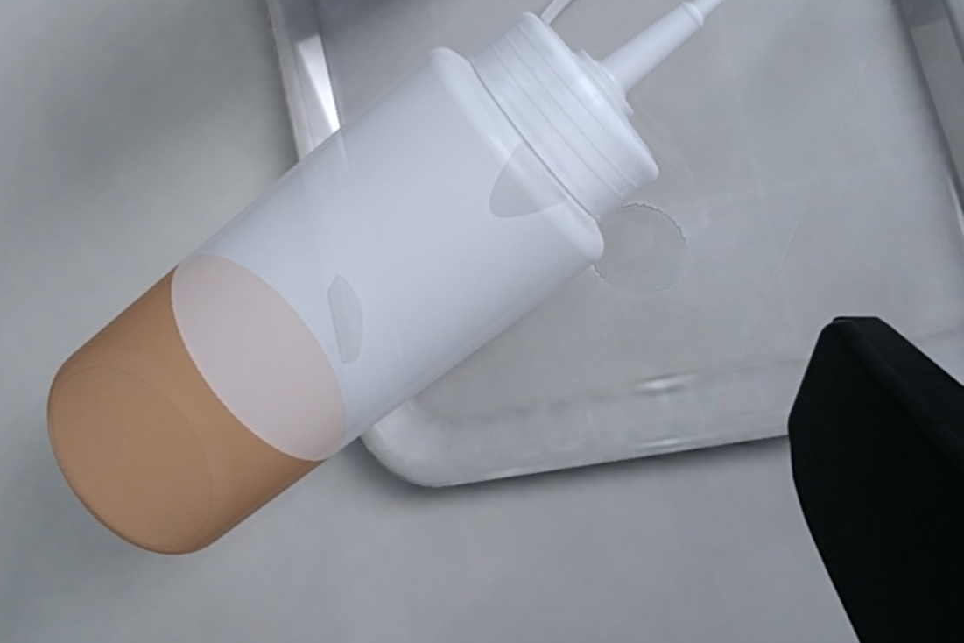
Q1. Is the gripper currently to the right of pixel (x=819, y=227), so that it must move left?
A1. No

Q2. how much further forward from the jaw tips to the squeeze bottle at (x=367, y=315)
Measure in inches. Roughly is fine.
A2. 3

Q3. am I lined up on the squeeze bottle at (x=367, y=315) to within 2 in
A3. No

